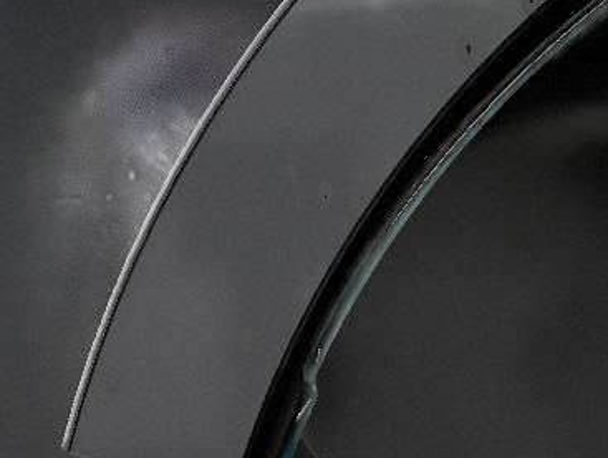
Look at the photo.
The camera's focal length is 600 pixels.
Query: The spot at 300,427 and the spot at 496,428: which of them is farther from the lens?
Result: The spot at 496,428
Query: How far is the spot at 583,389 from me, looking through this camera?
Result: Roughly 18 centimeters
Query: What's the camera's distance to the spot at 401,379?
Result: Roughly 17 centimeters
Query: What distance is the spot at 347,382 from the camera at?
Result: Roughly 17 centimeters
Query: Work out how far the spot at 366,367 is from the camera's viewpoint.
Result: Roughly 17 centimeters
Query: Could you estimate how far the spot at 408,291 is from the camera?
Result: Roughly 17 centimeters
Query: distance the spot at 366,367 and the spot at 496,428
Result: Roughly 4 centimeters
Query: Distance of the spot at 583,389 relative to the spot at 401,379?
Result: Roughly 5 centimeters
